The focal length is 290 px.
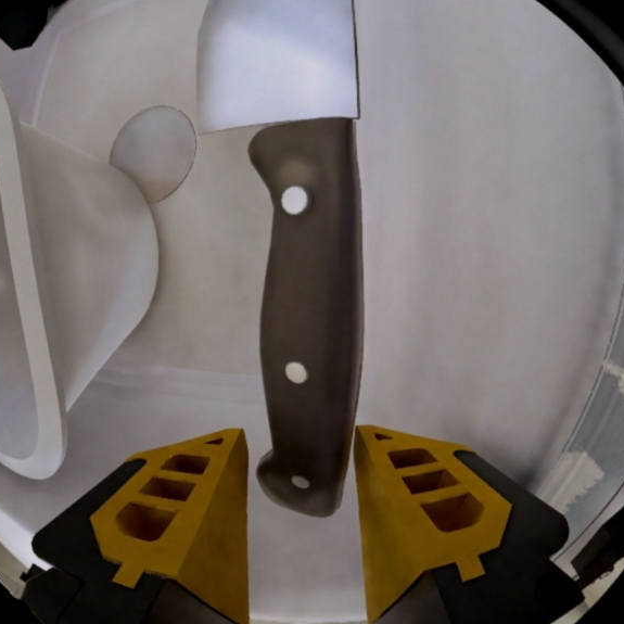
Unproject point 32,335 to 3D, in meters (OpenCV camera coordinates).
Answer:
(-0.090, 0.009, 0.063)

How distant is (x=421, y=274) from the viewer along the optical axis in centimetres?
11.9

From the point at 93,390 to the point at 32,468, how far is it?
12.0cm

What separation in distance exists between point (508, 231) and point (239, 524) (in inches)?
4.15

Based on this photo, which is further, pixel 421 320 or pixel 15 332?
pixel 15 332

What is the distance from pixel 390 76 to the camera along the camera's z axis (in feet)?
0.439

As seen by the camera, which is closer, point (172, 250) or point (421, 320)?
point (421, 320)

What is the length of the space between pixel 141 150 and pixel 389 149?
178mm

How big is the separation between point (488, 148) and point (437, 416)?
93mm

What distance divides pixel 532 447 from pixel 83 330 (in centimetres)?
16.2

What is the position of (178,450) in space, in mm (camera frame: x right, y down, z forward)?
(-34, 36, 64)

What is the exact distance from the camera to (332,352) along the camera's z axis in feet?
0.205

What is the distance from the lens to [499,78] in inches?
2.00

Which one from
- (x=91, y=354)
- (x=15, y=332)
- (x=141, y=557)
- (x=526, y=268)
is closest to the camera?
(x=141, y=557)

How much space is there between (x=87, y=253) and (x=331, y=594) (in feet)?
0.605

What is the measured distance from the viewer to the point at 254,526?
118mm

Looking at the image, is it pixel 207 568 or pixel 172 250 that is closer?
pixel 207 568

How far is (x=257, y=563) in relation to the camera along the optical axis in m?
0.098

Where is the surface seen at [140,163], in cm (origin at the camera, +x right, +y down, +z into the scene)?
(-13.0, -11.1, 17.2)

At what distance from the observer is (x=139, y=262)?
159 mm

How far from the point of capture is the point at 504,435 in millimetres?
59

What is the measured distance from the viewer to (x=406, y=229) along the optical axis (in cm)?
13.6

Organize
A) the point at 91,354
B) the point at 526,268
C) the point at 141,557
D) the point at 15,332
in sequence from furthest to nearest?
1. the point at 15,332
2. the point at 91,354
3. the point at 526,268
4. the point at 141,557
